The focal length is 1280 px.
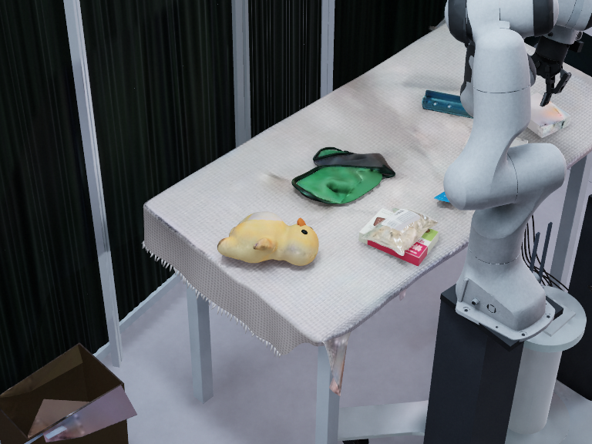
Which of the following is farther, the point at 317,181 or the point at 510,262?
the point at 317,181

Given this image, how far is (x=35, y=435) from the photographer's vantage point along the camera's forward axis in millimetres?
3055

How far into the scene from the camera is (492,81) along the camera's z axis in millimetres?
2437

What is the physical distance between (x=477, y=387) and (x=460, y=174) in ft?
1.940

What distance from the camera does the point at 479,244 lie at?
8.673 feet

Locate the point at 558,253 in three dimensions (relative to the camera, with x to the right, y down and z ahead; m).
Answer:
(0.756, 0.092, 3.680)

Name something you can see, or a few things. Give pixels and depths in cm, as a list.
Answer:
- yellow plush toy (279, 238): 281.8 cm

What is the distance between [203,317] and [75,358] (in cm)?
34.3

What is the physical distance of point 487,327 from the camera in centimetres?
270.8

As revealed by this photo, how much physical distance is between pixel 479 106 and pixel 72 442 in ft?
4.527

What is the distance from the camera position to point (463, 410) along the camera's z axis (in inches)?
116.11

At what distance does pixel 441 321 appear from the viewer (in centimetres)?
285.5

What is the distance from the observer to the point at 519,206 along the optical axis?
2.575 m

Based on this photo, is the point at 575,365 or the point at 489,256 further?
the point at 575,365

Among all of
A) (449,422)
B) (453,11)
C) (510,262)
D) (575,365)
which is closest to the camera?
(453,11)

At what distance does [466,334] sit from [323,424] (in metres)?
0.468

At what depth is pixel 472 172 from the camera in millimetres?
2497

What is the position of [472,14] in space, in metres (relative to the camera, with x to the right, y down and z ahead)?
(0.341, -0.402, 2.474)
